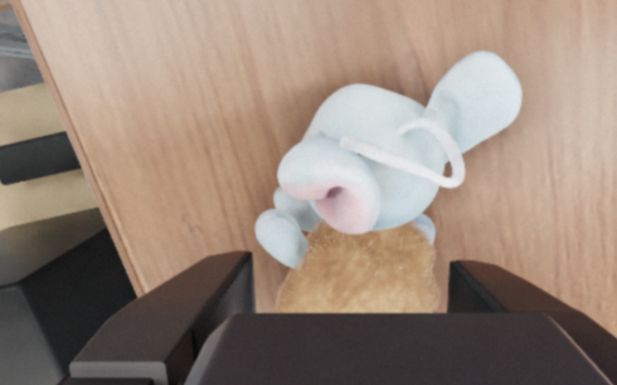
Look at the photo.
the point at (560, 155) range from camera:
0.101 m
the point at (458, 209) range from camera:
0.108 m
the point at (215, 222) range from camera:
0.114 m
